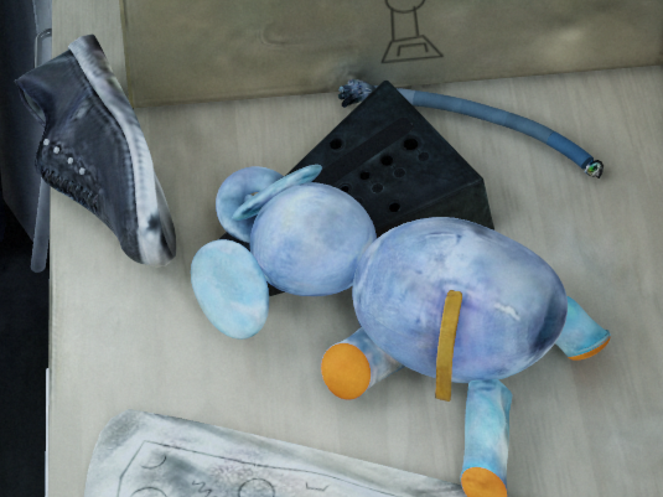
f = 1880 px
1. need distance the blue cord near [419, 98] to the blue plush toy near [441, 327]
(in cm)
My estimate is 33 centimeters.
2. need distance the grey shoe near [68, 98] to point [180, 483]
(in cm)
My estimate is 34 centimeters.
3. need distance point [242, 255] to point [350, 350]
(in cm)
My estimate is 10 centimeters.
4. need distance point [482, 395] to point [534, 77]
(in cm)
My estimate is 36 centimeters.
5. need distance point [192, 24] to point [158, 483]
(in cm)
My estimate is 38 centimeters.
